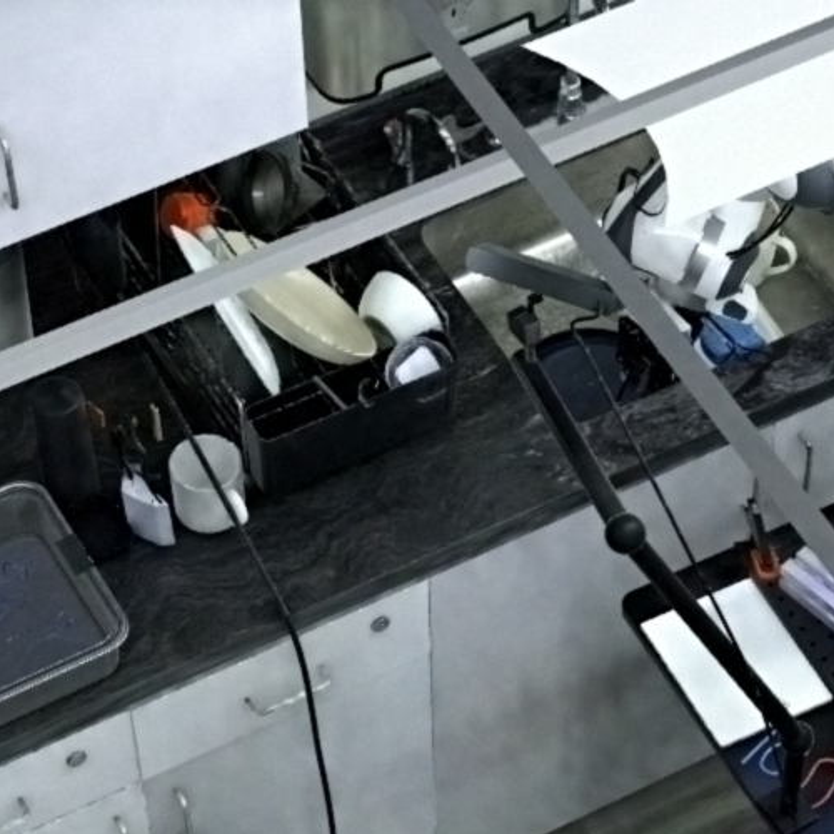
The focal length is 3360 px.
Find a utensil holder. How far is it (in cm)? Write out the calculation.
Position in the image: (299, 449)
Edge pixels: (248, 455), (458, 367)
Size in the image = sqrt((458 - 248)**2 + (455 - 367)**2) = 228 px
True size ~ 26.7 cm
Distance from the camera = focal length * true size / size in the image = 3360 * 26.7 / 228 = 393.5 cm
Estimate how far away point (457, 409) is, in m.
4.102
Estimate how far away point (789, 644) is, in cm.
404.7
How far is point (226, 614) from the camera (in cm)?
391.7
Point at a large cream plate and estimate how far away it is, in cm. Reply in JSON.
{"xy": [316, 319], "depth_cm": 400.1}
